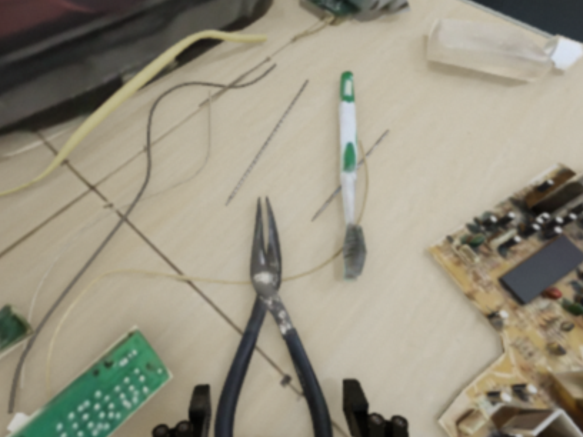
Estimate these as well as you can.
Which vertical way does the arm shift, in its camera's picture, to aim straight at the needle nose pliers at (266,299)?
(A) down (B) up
B
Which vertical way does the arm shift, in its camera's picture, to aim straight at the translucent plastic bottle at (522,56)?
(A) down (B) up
B
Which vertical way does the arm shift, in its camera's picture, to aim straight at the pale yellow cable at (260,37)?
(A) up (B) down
A
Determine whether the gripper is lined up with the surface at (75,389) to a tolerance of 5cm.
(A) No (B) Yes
A
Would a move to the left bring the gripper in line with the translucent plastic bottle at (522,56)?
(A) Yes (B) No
B
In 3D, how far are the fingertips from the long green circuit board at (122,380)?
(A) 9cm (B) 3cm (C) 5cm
A
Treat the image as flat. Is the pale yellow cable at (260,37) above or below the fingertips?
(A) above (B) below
A
